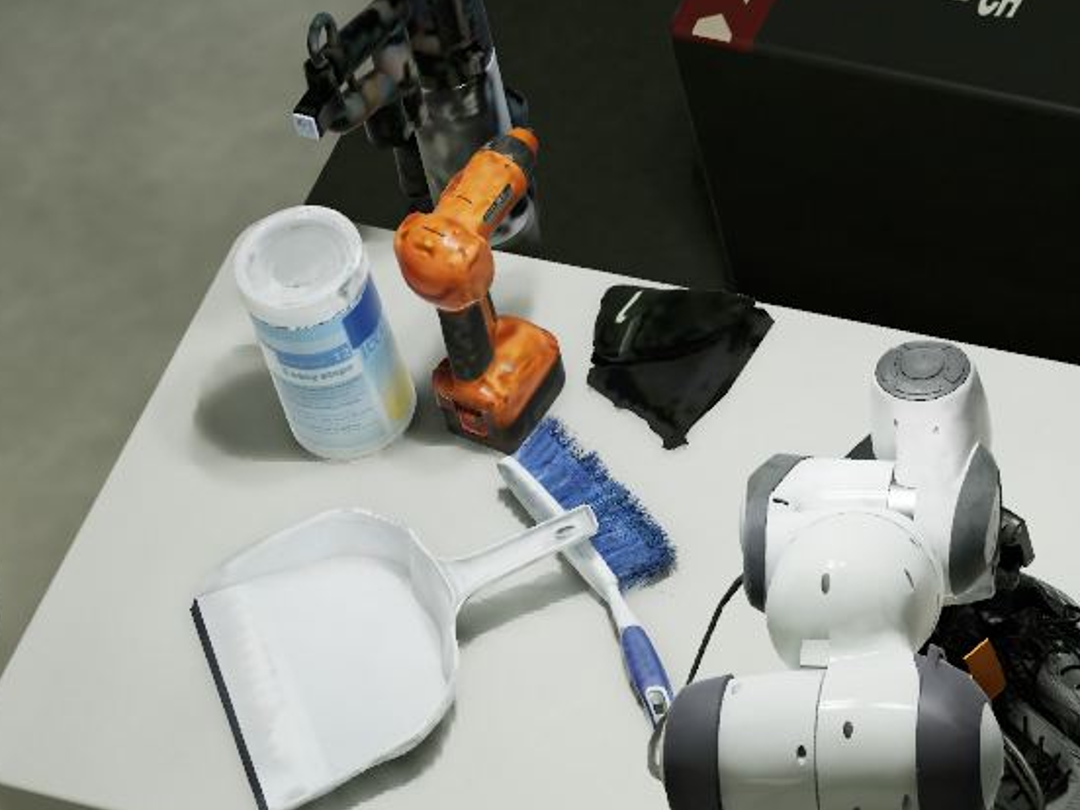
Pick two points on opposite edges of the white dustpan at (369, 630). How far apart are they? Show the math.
Physical size: about 33.3 cm
Opposite edges: (221, 699), (598, 526)
Apparent size = sqrt((598 - 221)^2 + (699 - 526)^2) = 415 px
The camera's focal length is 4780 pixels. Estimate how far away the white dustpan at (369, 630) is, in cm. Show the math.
Depth = focal length * physical size / apparent size = 4780 * 33.3 / 415 = 383.6 cm
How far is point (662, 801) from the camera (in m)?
3.714
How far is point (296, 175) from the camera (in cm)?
537.3
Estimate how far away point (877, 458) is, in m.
3.476
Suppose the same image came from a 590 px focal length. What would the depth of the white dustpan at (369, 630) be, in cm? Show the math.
Depth = focal length * physical size / apparent size = 590 * 33.3 / 415 = 47.3 cm
